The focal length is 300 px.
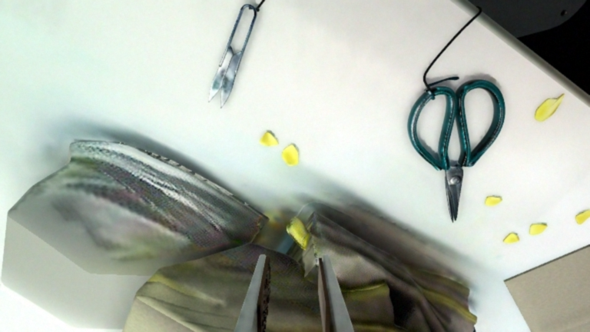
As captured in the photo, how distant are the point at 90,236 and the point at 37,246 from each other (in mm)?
62

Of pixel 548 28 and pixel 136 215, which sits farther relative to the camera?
pixel 548 28

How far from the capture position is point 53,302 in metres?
0.378

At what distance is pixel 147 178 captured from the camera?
0.330 metres

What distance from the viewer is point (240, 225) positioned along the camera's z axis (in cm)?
36.4

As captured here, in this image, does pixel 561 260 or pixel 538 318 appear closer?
pixel 561 260

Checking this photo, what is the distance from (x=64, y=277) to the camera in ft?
1.173

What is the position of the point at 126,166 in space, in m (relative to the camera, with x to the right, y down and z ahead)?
(-0.185, 0.000, 0.326)

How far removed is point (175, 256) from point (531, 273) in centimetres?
48.7

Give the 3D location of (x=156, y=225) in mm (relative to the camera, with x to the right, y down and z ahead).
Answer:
(-158, 68, 338)

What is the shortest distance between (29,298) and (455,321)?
1.797 feet

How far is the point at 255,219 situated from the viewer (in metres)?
0.375

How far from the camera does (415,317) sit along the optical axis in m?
0.349

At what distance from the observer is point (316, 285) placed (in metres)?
0.321

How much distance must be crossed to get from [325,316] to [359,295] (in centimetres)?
19.5

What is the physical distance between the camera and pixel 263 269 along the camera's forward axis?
0.175 metres

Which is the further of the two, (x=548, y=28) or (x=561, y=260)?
(x=548, y=28)
